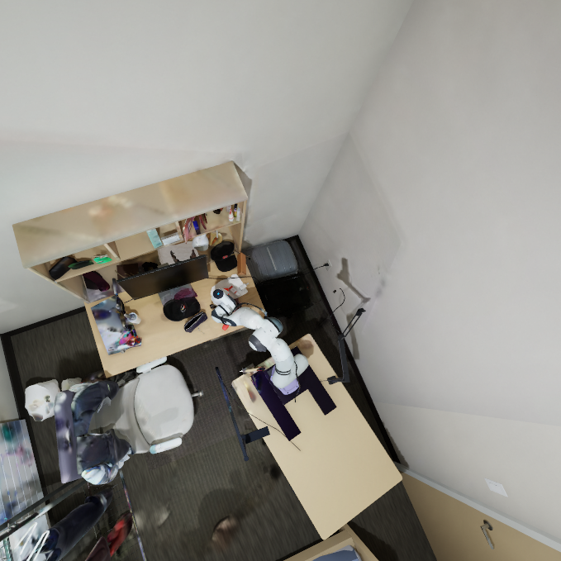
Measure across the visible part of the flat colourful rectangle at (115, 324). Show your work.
Actual size: about 40.1 cm
Endpoints: (105, 300), (126, 349)
Size in pixels = sqrt((126 - 105)^2 + (349 - 300)^2) = 53 px
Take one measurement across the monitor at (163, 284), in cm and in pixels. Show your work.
Actual size: about 53.1 cm
Endpoints: (130, 295), (207, 270)
Size in pixels = sqrt((207 - 130)^2 + (295 - 270)^2) = 81 px
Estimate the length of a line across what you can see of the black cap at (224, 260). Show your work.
Actual size: about 21.9 cm
Endpoints: (221, 243), (226, 271)
Size in pixels = sqrt((226 - 221)^2 + (271 - 243)^2) = 28 px
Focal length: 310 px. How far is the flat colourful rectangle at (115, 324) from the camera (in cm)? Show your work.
Depth = focal length * actual size / size in pixels = 310 * 40.1 / 53 = 234.5 cm
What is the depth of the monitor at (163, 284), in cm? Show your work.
Depth = focal length * actual size / size in pixels = 310 * 53.1 / 81 = 203.2 cm
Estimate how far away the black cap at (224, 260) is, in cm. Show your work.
Depth = focal length * actual size / size in pixels = 310 * 21.9 / 28 = 242.5 cm
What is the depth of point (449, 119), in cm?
129.2
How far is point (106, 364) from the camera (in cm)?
219.9
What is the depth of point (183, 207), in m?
1.68
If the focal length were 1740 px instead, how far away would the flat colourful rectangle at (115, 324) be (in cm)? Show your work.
Depth = focal length * actual size / size in pixels = 1740 * 40.1 / 53 = 1316.5 cm
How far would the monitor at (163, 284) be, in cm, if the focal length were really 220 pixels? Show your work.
Depth = focal length * actual size / size in pixels = 220 * 53.1 / 81 = 144.2 cm
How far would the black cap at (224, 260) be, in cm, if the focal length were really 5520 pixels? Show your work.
Depth = focal length * actual size / size in pixels = 5520 * 21.9 / 28 = 4317.4 cm
